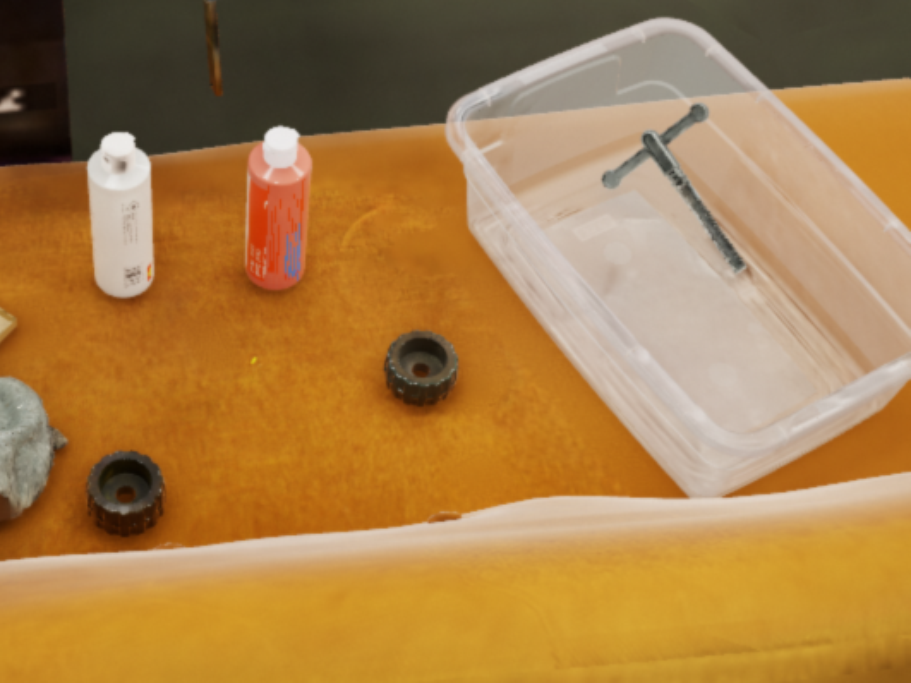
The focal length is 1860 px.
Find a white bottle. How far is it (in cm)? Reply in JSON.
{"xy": [114, 215], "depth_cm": 148.1}
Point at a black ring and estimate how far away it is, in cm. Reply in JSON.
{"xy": [414, 357], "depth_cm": 153.3}
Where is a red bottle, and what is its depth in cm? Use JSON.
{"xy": [271, 232], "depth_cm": 152.1}
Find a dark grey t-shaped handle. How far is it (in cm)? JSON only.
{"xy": [654, 141], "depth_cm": 165.4}
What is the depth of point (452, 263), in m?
1.62
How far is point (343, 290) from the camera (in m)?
1.59
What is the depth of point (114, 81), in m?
2.39
